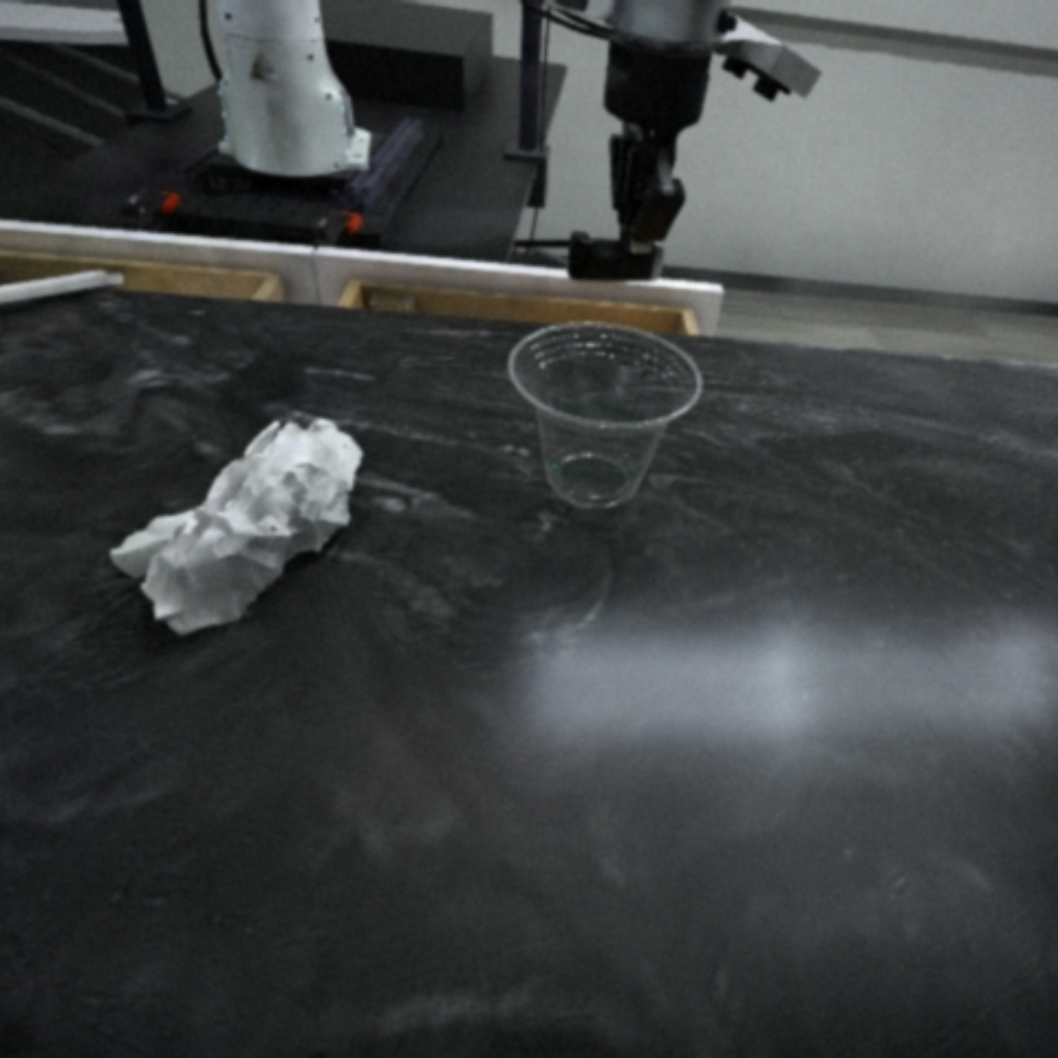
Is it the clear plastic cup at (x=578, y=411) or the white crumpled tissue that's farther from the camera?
clear plastic cup
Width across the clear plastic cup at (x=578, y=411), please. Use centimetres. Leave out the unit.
9.0
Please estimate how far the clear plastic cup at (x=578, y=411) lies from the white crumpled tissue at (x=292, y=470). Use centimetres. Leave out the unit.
16.5
